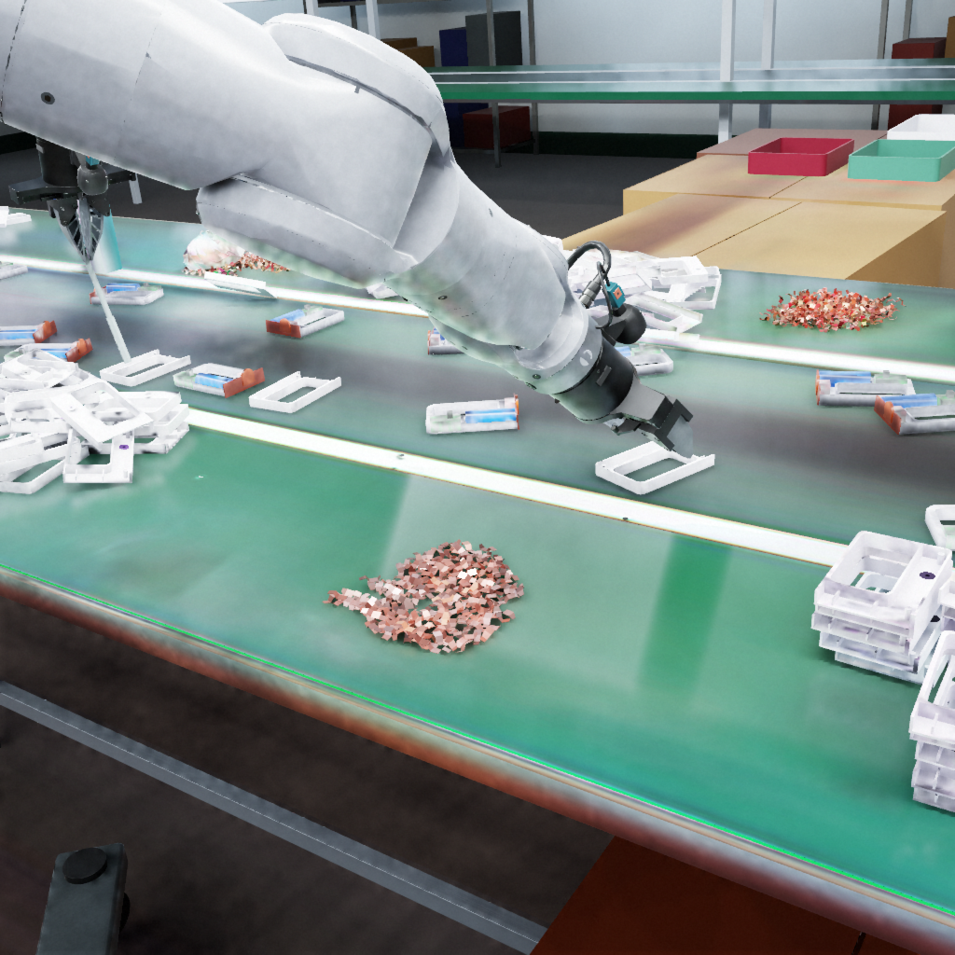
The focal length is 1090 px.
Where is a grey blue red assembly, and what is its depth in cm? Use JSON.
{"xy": [826, 394], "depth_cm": 116.1}
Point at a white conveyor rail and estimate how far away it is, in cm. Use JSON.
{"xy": [479, 480], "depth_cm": 103.2}
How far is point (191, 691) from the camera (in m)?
2.035
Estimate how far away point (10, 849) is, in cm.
168.7
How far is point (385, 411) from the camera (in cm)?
122.1
